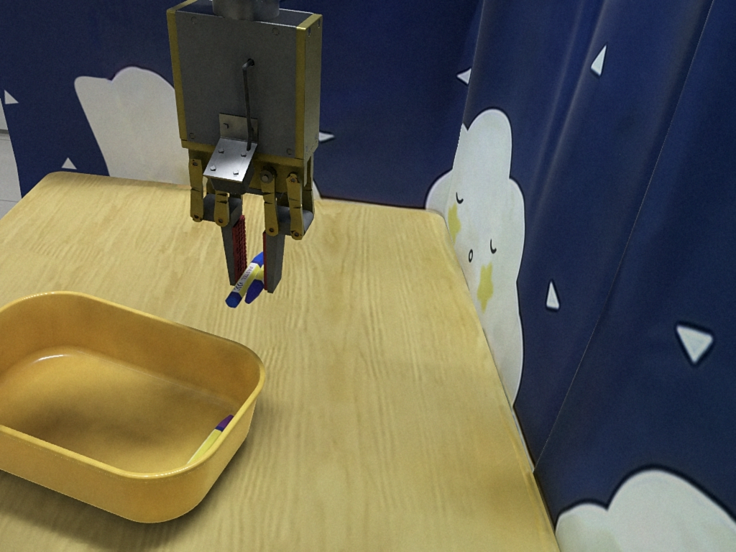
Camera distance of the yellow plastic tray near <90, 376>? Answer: It's roughly 0.572m from the lens.
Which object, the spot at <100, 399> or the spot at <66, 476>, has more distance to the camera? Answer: The spot at <100, 399> is deeper.
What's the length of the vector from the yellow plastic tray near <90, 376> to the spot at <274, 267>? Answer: Best guess: 0.215m.
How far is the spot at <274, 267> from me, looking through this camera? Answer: Around 0.503m.
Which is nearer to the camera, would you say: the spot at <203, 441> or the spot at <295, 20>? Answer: The spot at <295, 20>, it seems.
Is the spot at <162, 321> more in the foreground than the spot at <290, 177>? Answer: No.
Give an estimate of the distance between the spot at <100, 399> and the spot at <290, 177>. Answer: About 0.272m.
